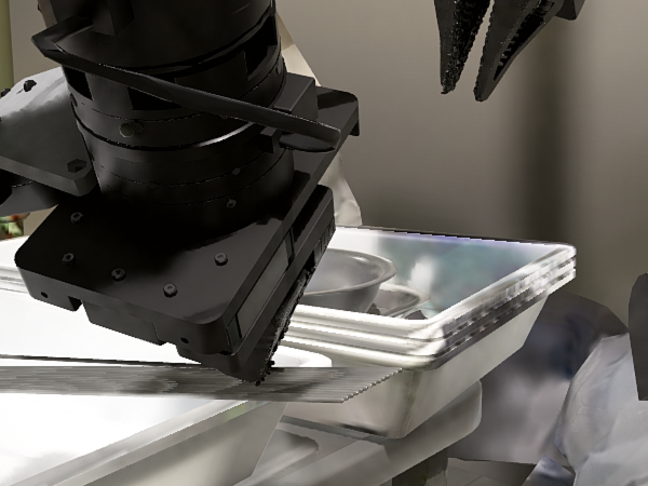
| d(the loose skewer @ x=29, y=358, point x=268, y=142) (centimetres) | 23 |
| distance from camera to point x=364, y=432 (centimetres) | 50 |
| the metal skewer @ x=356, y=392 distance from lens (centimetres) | 36 |
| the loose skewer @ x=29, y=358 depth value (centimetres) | 41 |
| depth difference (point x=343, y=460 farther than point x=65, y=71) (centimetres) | 25 |
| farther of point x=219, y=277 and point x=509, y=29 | point x=509, y=29 |
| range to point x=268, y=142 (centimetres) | 23 |
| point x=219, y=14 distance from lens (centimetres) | 20 |
